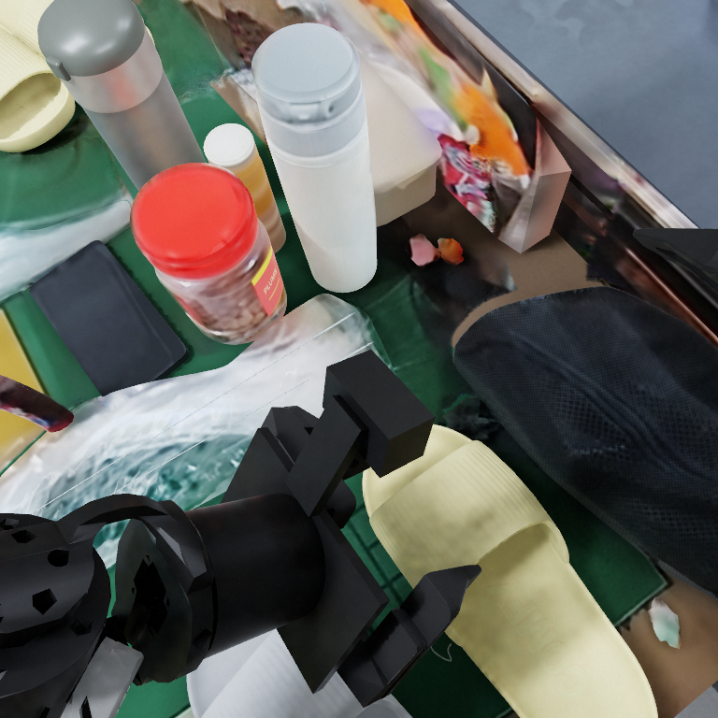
- At what distance from the camera does the black mesh bag at (654, 412) appear in cm? Round it.
- roughly 39 cm
- depth of the snack bag at (438, 60)
Measure in cm. Round it.
- roughly 42 cm
- Would the grey bottle at (169, 141) be more than 20 cm from the camera in this shot? Yes or no?
- yes
- which is deeper the clear jar at (223, 310) or the point at (152, 509)
- the clear jar at (223, 310)
- How far is the point at (238, 290) from where the picture was taken in cm? Round it.
- roughly 43 cm
- What's the camera-distance offset of the black phone at (124, 337) beyond the point at (703, 527) in cm? Round it.
- roughly 13 cm
- i need the depth for the point at (280, 171)
Measure in cm. Round it.
- roughly 38 cm
- Depth-wise, the point at (546, 550) or the point at (190, 592): which comes first?
- the point at (190, 592)
